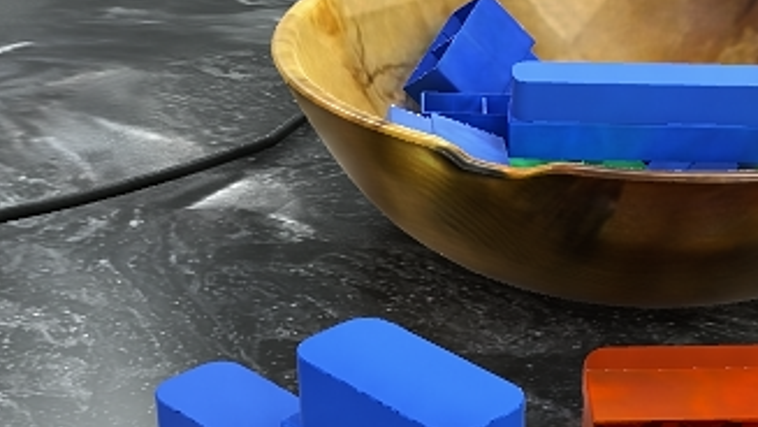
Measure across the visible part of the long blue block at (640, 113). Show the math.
True span ≈ 4.7 cm
Edges: (640, 160), (642, 63)
Apparent span = √((642 − 640)² + (160 − 63)²) = 97 px
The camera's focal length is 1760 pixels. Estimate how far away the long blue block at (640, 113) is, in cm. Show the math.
Distance from the camera = focal length × true span ÷ apparent span = 1760 × 4.7 ÷ 97 = 85.3 cm
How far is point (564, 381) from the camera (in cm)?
72.9
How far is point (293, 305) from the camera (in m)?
0.79
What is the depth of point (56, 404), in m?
0.71
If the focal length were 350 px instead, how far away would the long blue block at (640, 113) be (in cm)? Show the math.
Distance from the camera = focal length × true span ÷ apparent span = 350 × 4.7 ÷ 97 = 17.0 cm
